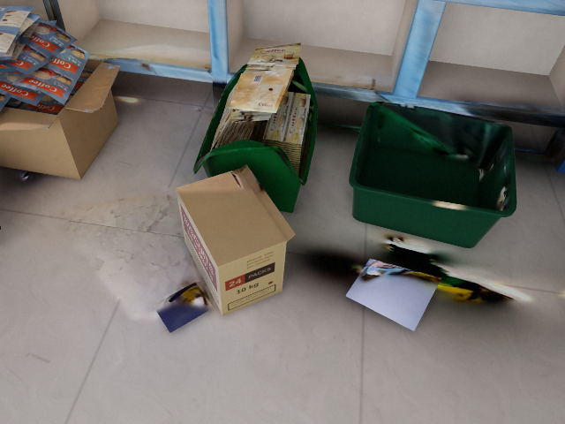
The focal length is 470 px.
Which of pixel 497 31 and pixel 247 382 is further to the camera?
pixel 497 31

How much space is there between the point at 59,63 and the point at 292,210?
0.78 m

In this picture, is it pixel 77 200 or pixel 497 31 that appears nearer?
pixel 77 200

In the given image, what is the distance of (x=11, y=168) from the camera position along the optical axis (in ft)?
4.78

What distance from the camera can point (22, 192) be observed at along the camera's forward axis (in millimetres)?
1394

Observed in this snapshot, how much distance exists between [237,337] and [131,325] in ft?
0.84

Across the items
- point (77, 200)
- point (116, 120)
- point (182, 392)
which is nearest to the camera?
point (182, 392)

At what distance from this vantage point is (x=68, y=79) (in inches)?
51.50

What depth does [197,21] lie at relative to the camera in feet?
5.71

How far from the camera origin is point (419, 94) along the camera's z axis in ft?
5.14

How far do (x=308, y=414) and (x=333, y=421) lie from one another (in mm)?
54

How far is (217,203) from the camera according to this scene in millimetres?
1115

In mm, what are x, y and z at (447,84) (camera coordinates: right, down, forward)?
(570, -442, 1621)

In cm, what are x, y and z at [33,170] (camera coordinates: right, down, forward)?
(-77.0, -13.0, 144.6)

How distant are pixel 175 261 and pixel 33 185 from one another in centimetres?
53.0

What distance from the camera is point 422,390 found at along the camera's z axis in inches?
41.78

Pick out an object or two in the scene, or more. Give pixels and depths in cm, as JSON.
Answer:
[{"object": "beige coffee sachets", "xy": [259, 94], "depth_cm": 118.2}, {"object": "brown cardboard carton", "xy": [256, 283], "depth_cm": 112.4}, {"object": "flat lilac rectangle", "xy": [401, 299], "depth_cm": 116.0}, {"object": "dark green crate", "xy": [440, 192], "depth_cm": 149.2}]

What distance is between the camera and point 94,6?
1.72 metres
